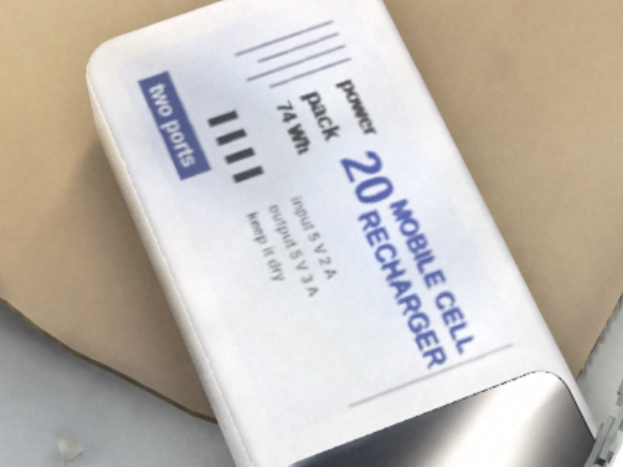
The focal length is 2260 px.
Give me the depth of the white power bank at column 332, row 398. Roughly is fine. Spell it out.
forty-six centimetres
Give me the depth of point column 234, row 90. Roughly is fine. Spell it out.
forty-nine centimetres
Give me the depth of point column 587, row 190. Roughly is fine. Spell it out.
fifty-one centimetres
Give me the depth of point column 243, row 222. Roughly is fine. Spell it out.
forty-eight centimetres
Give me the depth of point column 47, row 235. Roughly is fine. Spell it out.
fifty-one centimetres
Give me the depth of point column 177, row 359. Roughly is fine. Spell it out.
forty-nine centimetres
